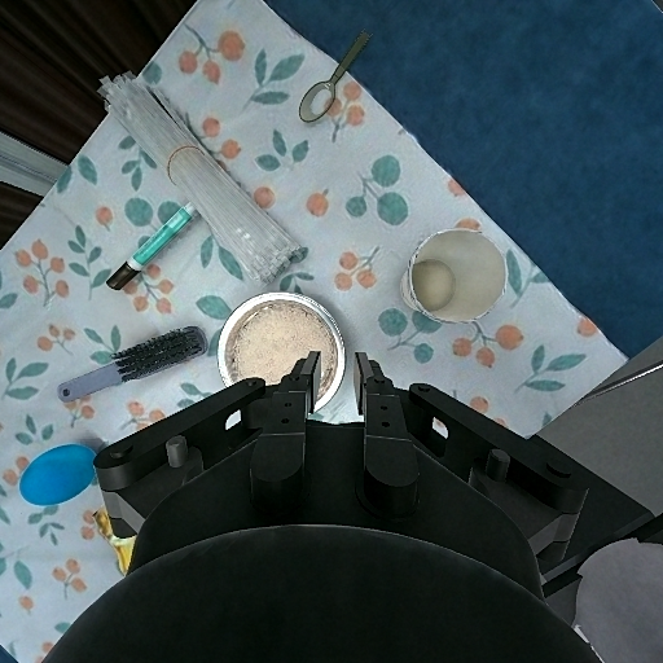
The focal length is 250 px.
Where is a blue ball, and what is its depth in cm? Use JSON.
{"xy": [38, 479], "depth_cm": 26.3}
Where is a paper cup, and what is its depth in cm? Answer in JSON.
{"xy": [452, 268], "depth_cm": 24.9}
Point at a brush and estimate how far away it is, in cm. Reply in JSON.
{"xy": [171, 352], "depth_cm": 27.2}
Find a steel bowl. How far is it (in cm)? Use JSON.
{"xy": [233, 333], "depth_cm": 26.1}
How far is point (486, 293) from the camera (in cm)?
20.2
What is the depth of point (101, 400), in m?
0.315
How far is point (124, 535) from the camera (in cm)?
6.9
